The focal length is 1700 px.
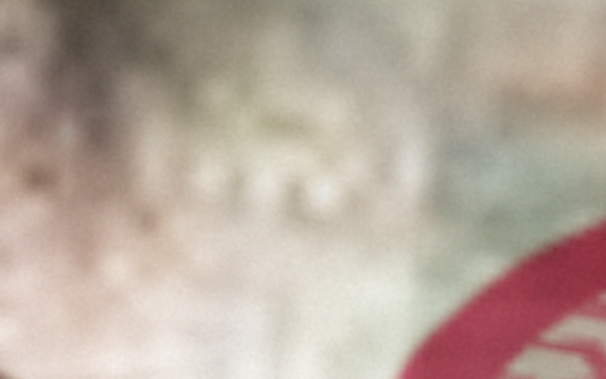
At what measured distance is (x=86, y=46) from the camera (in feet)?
0.287

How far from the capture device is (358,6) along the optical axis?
87 mm

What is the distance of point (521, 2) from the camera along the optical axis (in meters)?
0.087

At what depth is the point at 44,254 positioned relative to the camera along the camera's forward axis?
0.295 ft

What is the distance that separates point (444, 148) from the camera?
89 mm

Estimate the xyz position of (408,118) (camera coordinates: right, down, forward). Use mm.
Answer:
(5, -4, 88)

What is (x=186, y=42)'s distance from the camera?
0.087 metres

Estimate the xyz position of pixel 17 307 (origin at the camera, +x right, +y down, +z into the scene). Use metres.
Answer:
(-0.015, 0.006, 0.091)

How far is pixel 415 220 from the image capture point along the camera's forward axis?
9.0 cm

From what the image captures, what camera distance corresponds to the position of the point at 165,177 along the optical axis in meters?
0.089

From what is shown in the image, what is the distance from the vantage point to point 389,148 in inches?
3.49
